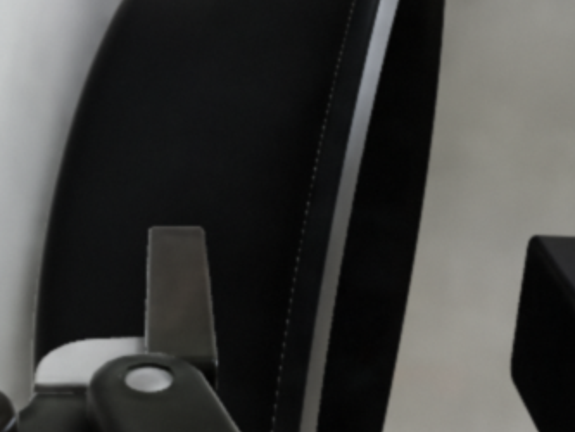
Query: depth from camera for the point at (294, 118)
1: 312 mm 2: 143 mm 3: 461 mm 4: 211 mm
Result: 4
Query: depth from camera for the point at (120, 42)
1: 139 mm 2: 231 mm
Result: 2
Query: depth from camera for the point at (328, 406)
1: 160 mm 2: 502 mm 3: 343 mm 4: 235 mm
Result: 3
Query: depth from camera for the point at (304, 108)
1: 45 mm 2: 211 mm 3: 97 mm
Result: 2
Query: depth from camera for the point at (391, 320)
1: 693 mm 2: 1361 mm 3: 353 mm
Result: 3
